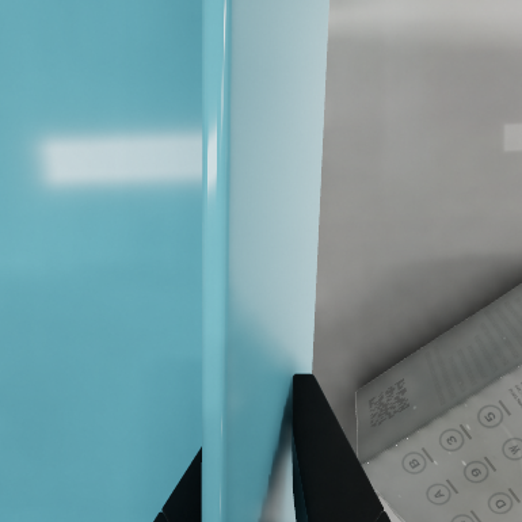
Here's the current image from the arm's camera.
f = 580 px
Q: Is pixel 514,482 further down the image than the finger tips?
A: Yes.
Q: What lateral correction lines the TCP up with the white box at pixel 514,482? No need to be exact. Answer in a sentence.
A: The left/right displacement of the white box at pixel 514,482 relative to the tool tip is 11 cm to the right.
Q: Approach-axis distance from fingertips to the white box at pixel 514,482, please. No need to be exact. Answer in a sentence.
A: The approach depth from the fingertips to the white box at pixel 514,482 is about 10 cm.
